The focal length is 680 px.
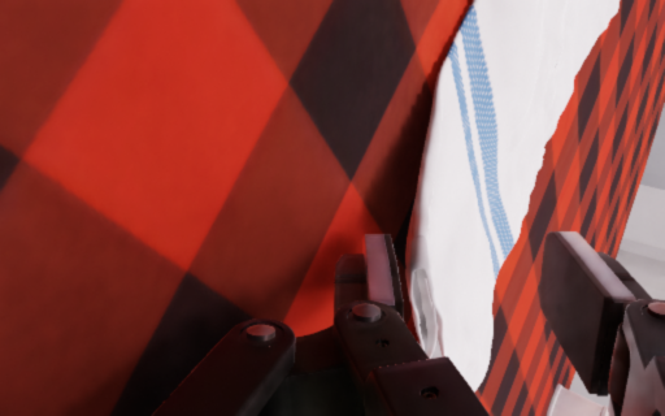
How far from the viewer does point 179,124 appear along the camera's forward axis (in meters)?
0.11

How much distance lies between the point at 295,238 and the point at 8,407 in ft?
0.23

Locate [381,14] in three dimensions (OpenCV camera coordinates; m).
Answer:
(0.011, -0.044, 0.155)

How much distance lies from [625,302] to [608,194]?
1.679 feet

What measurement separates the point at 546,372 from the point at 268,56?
0.52 metres

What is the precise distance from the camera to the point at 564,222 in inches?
17.51

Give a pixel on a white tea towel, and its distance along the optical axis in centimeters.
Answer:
(476, 202), 24.7 centimeters

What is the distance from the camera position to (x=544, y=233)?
0.40 m

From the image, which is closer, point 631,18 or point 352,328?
point 352,328

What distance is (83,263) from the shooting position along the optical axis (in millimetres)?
98

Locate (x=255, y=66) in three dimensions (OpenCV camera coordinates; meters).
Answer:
(-0.014, -0.025, 0.120)

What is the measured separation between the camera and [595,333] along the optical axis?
5.29 inches

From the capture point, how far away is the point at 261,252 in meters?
0.14

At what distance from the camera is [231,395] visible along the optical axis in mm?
100

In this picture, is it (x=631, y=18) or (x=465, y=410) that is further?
(x=631, y=18)

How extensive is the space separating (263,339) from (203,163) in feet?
0.10

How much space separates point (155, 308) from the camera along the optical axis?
0.12 metres

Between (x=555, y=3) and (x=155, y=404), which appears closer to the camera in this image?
(x=155, y=404)
